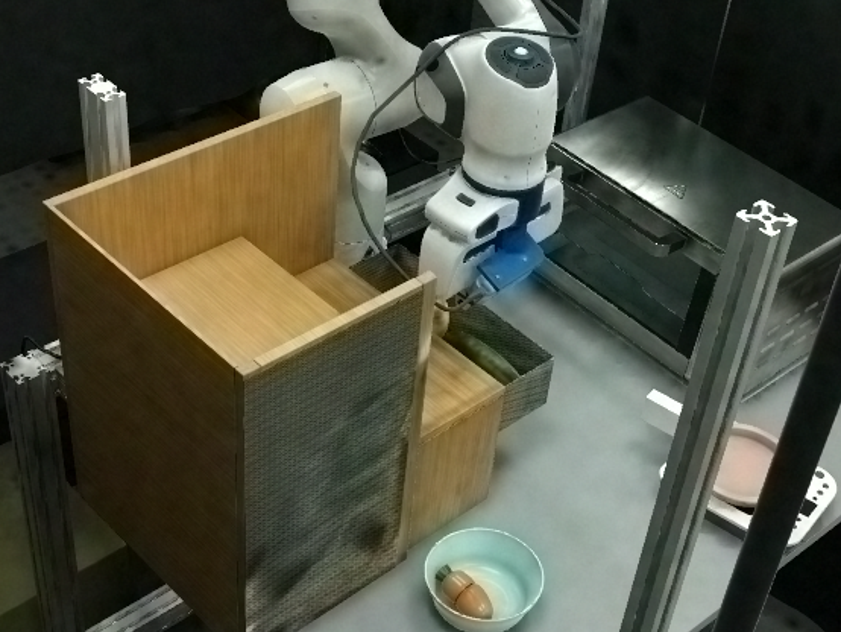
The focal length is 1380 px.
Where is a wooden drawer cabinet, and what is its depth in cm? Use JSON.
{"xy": [199, 360], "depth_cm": 119.7}
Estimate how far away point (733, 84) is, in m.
2.219
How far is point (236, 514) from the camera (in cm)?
127.5
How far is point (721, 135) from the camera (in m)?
2.281
